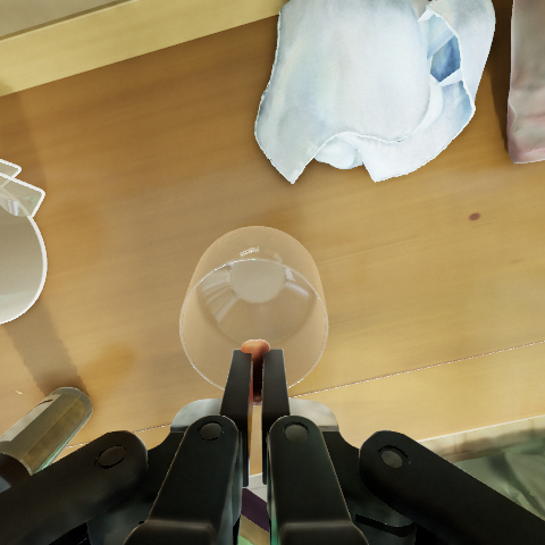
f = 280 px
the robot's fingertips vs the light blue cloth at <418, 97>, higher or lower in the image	lower
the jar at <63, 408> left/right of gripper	left
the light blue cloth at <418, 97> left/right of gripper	right
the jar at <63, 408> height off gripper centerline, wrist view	10.2cm down
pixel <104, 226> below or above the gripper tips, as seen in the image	above
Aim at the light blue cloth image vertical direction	up
